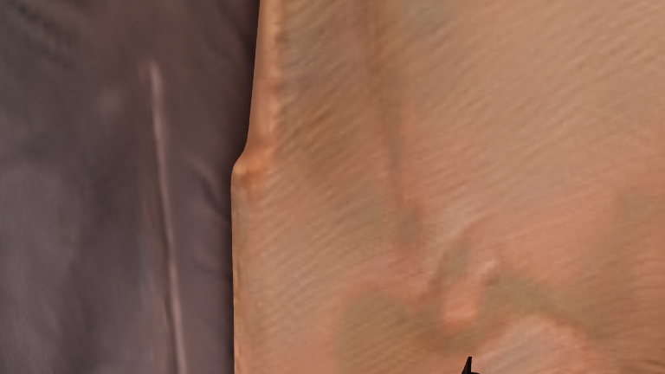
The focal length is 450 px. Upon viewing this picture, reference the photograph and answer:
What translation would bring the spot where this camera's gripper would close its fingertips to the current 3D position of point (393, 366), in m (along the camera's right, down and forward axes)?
(0.015, -0.003, 0.009)

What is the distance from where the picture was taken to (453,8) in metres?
0.098

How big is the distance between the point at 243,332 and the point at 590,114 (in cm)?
9.4

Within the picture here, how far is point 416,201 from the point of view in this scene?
103 mm

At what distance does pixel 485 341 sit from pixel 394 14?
0.078 metres

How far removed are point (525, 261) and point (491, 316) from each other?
0.60 inches

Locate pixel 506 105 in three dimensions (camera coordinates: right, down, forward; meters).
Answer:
(0.039, -0.018, 0.101)

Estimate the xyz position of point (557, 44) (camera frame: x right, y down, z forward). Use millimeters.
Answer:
(50, -31, 100)

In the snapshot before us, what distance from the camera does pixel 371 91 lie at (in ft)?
0.326

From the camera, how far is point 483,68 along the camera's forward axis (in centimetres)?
10.0

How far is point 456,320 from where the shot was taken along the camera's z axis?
107 mm

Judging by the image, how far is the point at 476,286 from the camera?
106 mm

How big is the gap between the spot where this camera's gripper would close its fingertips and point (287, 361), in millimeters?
14

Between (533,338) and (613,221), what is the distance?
0.033 metres

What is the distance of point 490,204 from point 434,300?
2.6 centimetres

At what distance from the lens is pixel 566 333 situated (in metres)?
0.108

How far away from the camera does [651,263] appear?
0.350 ft

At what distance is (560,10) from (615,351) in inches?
3.18

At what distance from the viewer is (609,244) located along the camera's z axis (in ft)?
0.347

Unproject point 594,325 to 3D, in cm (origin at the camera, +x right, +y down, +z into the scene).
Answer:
(6.3, 3.3, 10.8)

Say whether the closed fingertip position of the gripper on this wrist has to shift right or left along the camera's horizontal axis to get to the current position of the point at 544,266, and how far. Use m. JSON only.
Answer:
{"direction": "right", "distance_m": 0.050}
